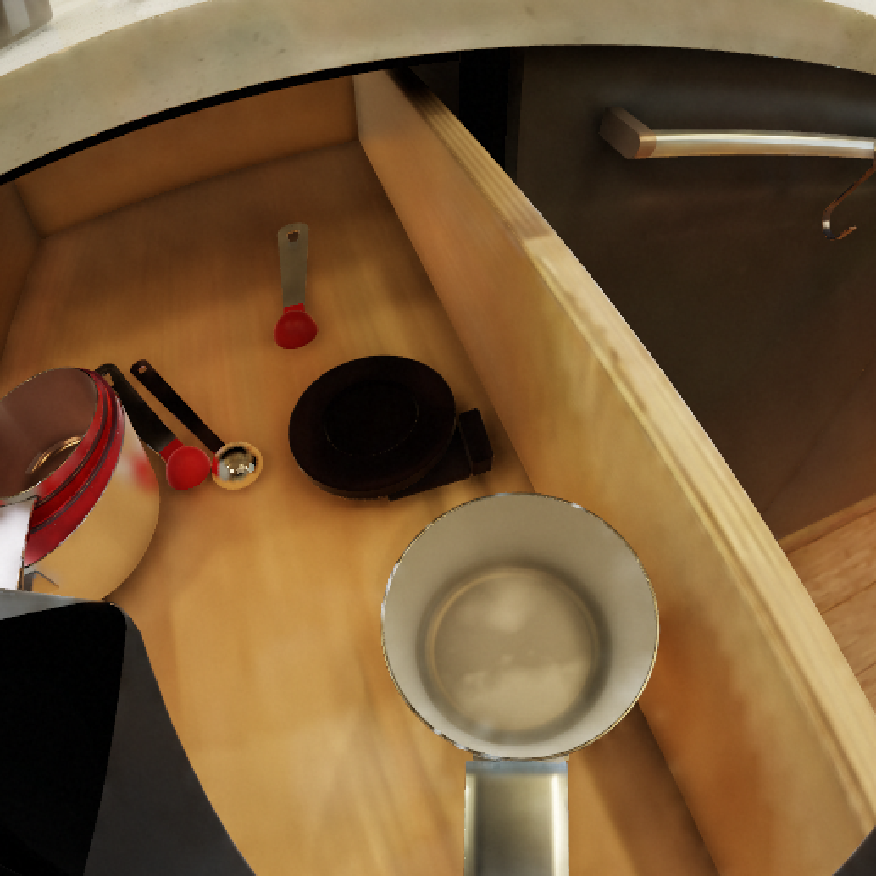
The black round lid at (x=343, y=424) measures 0.061m across.
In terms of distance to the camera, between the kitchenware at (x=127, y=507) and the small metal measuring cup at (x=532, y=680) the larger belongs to the kitchenware.
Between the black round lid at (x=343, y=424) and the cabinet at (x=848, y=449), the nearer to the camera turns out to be the black round lid.
